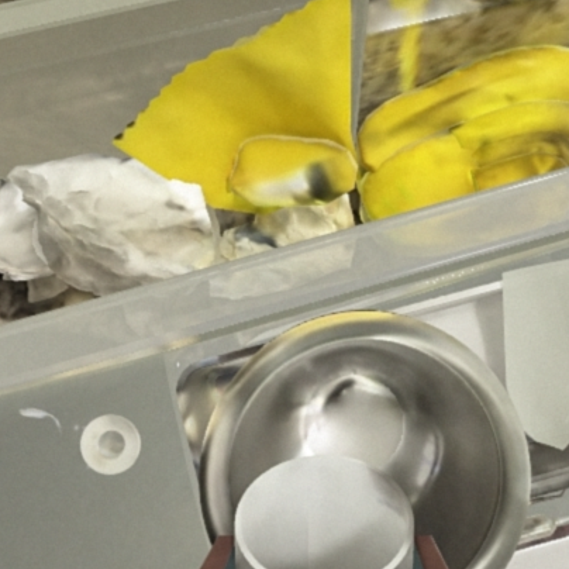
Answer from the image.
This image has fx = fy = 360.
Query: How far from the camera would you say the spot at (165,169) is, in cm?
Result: 18.9
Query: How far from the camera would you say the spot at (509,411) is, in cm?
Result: 11.5
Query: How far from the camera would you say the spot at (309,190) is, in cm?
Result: 17.4
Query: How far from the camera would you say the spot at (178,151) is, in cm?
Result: 18.2
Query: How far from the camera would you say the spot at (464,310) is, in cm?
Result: 17.2
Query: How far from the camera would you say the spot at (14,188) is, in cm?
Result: 21.1
